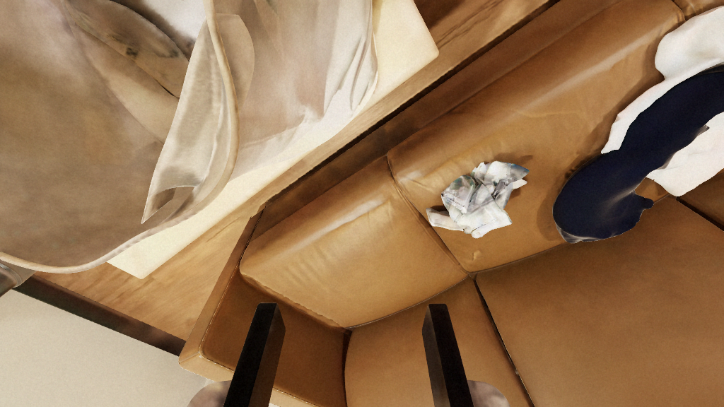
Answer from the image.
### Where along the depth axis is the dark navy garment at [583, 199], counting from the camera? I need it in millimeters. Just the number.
603

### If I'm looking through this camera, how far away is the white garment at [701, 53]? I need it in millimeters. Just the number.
464

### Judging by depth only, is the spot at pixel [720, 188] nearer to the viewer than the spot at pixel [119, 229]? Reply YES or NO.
NO

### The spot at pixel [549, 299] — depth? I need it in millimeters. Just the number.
762

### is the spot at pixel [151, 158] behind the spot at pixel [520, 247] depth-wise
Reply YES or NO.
NO

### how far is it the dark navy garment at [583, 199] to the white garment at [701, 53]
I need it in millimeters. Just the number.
299

